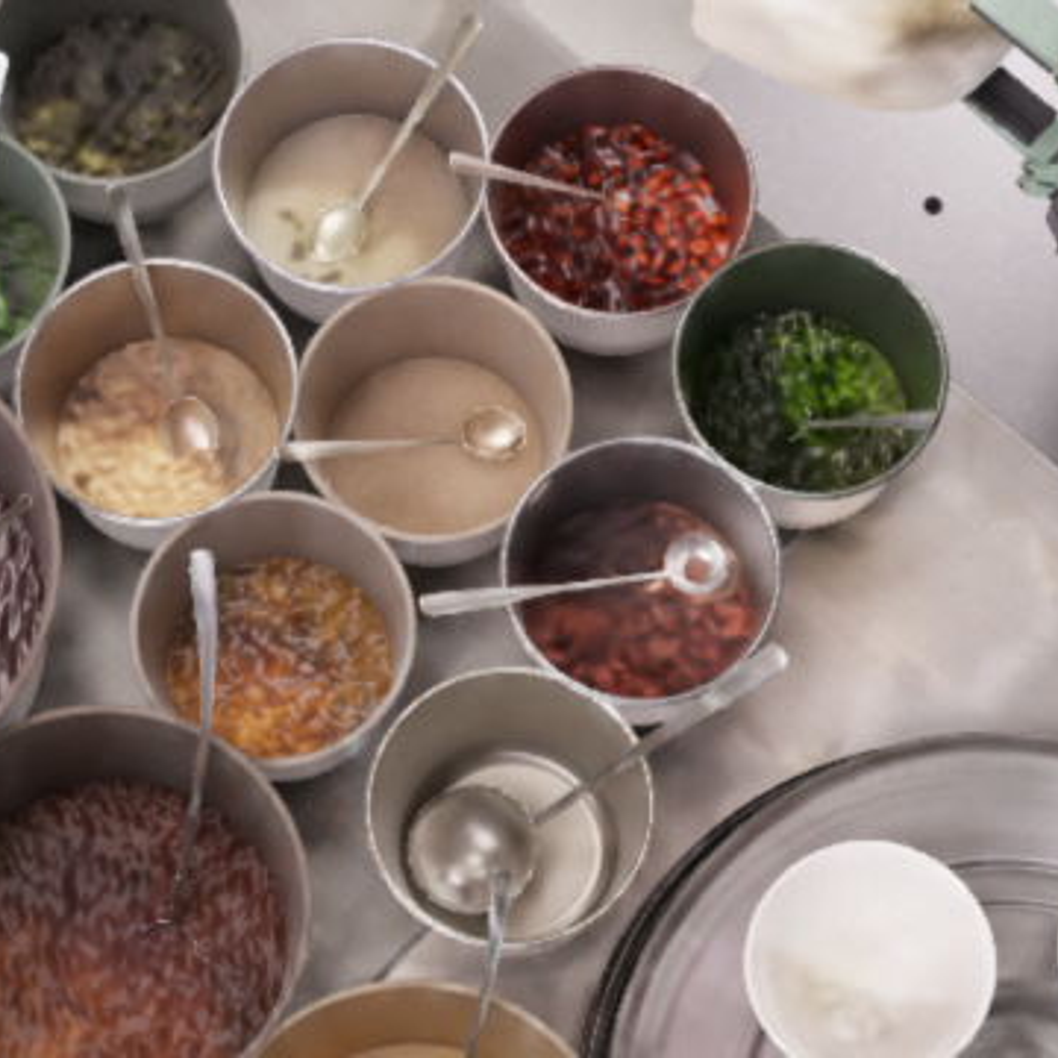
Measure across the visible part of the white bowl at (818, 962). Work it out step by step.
True size ≈ 11.4 cm
Opposite edges: (747, 949), (995, 949)
Apparent size = 995 − 747 = 248 px
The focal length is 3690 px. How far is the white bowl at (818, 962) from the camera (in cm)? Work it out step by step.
Distance from the camera = focal length × true size ÷ apparent size = 3690 × 11.4 ÷ 248 = 169.6 cm
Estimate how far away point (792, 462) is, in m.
1.844
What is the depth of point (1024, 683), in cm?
183.8
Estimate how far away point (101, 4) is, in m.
1.895
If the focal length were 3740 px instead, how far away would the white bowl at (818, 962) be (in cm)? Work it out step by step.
Distance from the camera = focal length × true size ÷ apparent size = 3740 × 11.4 ÷ 248 = 171.9 cm
